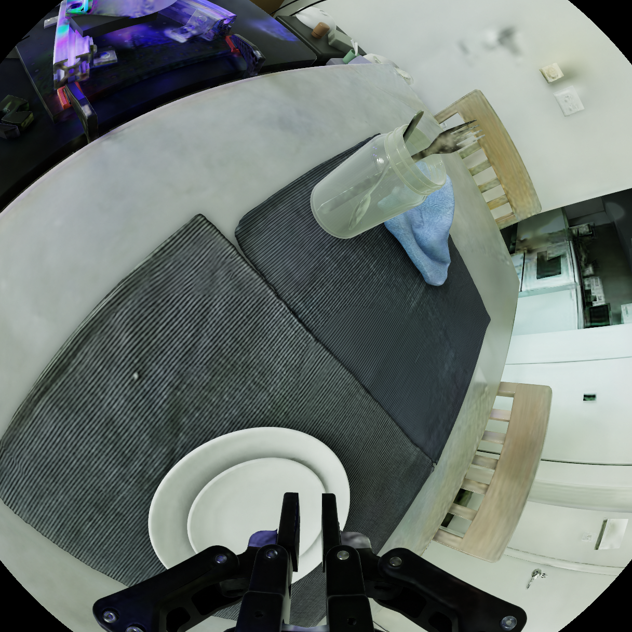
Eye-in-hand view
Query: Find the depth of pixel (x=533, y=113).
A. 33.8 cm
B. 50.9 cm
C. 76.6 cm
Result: C. 76.6 cm
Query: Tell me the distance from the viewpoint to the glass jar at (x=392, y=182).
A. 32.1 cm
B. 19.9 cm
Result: B. 19.9 cm
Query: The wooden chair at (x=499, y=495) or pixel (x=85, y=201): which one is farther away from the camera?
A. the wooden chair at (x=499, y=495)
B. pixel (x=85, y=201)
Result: A. the wooden chair at (x=499, y=495)
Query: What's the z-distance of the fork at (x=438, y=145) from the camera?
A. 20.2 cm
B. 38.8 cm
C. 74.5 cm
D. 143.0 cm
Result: A. 20.2 cm
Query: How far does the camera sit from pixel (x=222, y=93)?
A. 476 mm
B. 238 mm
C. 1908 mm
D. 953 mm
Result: B. 238 mm
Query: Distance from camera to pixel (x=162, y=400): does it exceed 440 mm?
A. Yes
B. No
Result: B. No
